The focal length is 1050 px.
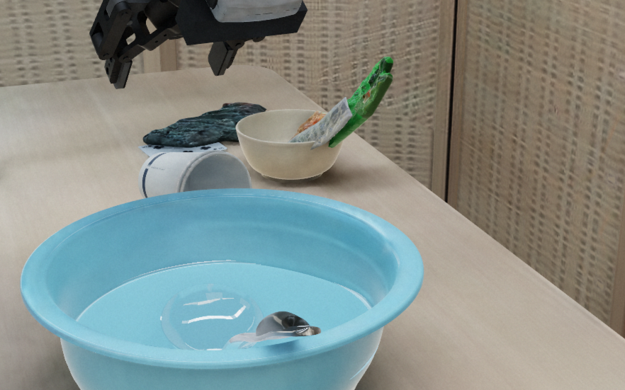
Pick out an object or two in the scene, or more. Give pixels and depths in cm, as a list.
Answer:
- silver ladle (293, 323): 55.6 cm
- grey flat packet (319, 129): 105.1 cm
- green snack bag (380, 81): 100.3 cm
- paper cup (161, 179): 96.5 cm
- cream bowl (268, 129): 114.4 cm
- dark crumpled cloth (184, 137): 118.3 cm

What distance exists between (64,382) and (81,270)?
3.13 inches

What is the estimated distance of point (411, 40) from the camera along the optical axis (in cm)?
170.3

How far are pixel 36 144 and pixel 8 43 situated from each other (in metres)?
0.617

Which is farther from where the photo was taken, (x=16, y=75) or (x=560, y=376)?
(x=16, y=75)

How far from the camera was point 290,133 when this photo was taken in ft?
3.777

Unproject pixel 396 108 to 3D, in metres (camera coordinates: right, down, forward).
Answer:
(0.139, -0.143, 1.750)

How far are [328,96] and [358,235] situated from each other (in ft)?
3.395

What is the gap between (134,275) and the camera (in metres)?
0.776

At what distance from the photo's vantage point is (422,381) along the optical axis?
730mm

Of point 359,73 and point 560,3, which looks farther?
point 359,73

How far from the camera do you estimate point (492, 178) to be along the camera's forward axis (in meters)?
1.634

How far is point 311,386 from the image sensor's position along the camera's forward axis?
24.23 inches

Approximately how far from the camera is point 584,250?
4.639 ft

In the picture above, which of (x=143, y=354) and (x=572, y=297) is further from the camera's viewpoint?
(x=572, y=297)

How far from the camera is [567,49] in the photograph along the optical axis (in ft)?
4.573

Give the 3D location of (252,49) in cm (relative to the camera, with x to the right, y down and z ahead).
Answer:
(-10.0, -24.3, 176.2)

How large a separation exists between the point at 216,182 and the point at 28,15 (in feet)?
2.880
